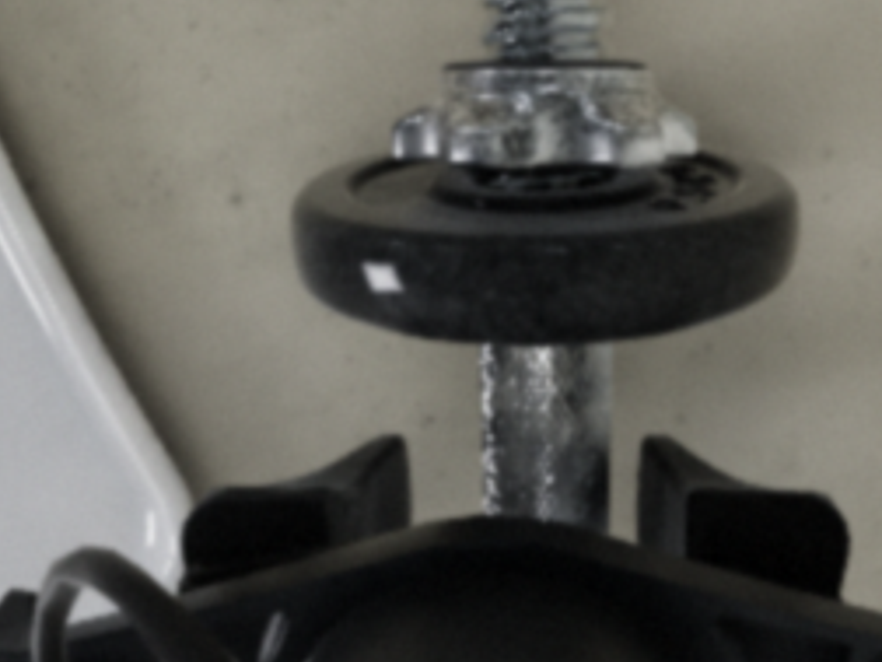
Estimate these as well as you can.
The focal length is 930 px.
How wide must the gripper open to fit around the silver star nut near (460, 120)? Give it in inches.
0.7
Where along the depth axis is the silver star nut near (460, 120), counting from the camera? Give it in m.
0.145
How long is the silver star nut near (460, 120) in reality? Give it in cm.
5.1
